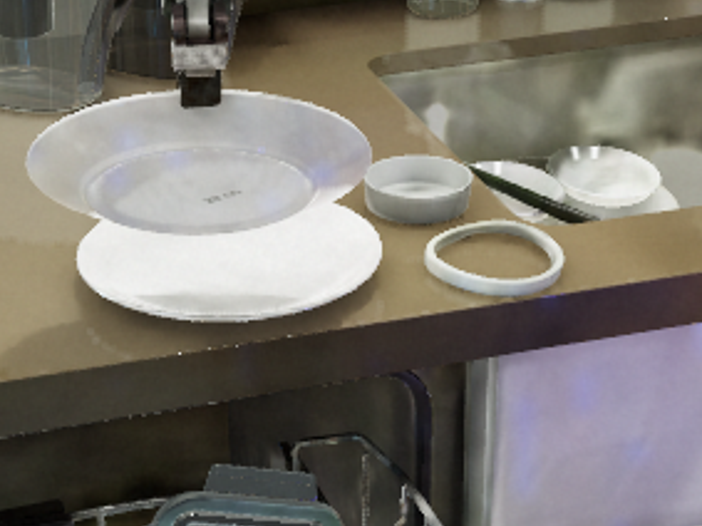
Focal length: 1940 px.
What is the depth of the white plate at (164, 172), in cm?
111.3
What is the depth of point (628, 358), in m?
1.309
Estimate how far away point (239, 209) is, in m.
1.162
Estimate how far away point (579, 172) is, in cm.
162.7
